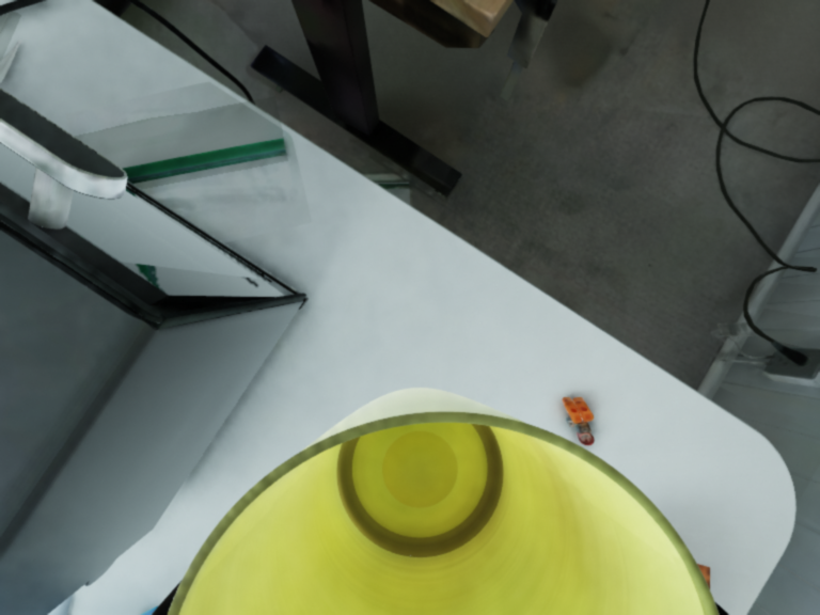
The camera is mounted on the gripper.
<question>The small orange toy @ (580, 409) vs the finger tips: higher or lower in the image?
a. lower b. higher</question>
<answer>b</answer>
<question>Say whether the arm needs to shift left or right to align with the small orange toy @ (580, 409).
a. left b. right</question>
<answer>b</answer>
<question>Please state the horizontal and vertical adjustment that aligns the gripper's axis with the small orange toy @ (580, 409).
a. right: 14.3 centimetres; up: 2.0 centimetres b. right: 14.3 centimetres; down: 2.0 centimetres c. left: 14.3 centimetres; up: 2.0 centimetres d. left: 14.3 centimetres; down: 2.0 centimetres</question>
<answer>b</answer>
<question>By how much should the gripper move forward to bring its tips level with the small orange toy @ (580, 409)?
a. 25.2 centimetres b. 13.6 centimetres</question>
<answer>a</answer>
